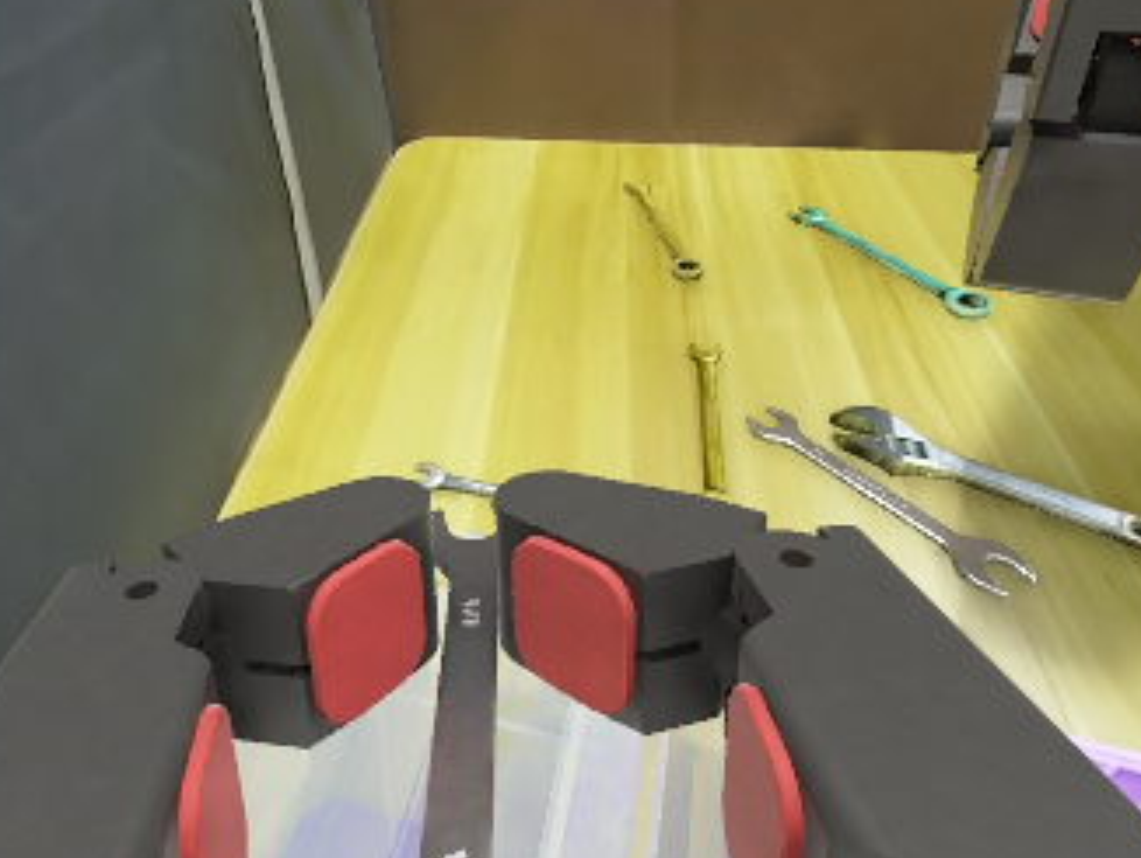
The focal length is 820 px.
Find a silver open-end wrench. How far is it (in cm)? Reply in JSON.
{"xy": [967, 555], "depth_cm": 39.1}
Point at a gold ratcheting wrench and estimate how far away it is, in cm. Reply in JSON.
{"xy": [708, 432], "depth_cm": 46.4}
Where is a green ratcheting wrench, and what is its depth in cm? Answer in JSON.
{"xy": [953, 306], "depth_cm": 54.6}
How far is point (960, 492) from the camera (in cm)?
42.9
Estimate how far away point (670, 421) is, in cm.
48.1
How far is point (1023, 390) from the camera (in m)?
0.489
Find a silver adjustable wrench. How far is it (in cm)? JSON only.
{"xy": [908, 457], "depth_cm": 43.7}
